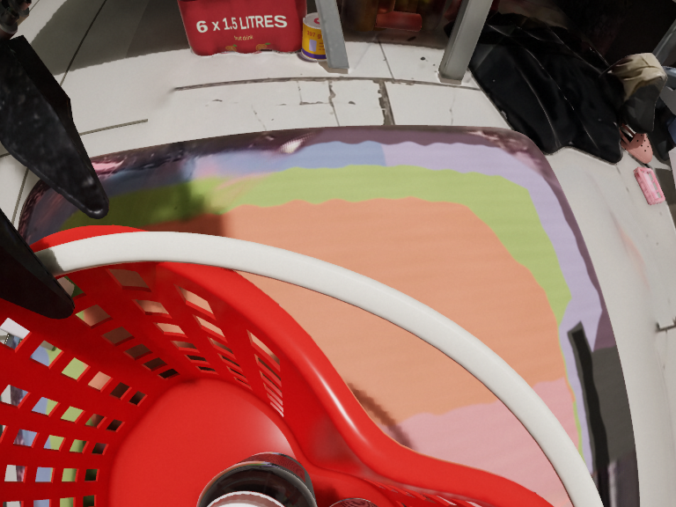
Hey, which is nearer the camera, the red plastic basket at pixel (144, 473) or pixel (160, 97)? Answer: The red plastic basket at pixel (144, 473)
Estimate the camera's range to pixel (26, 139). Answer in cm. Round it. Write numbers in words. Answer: Seven centimetres
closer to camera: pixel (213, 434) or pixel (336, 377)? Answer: Pixel (336, 377)
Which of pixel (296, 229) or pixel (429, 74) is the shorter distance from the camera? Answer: Pixel (296, 229)
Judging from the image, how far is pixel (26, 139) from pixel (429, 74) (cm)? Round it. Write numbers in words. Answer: Eighty-four centimetres
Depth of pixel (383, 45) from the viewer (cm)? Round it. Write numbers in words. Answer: Eighty centimetres
